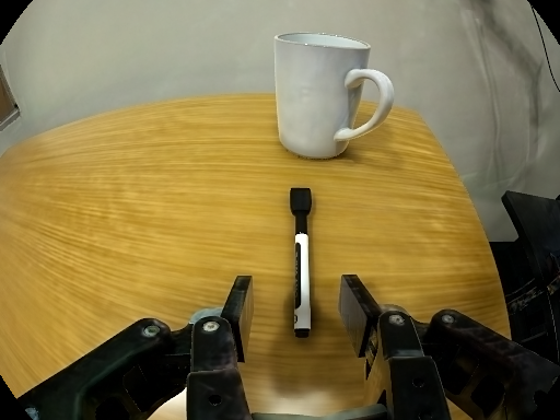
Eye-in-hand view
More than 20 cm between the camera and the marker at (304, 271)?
No.
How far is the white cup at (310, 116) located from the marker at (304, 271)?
13.2 cm.
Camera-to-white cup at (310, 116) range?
18.7 cm.
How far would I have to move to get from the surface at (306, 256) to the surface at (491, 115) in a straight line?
71.8 cm.
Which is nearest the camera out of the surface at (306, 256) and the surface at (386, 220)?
The surface at (306, 256).
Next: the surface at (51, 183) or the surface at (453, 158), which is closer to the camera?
The surface at (51, 183).
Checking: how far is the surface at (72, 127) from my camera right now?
36.2 cm.
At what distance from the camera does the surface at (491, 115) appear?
40.1 cm.
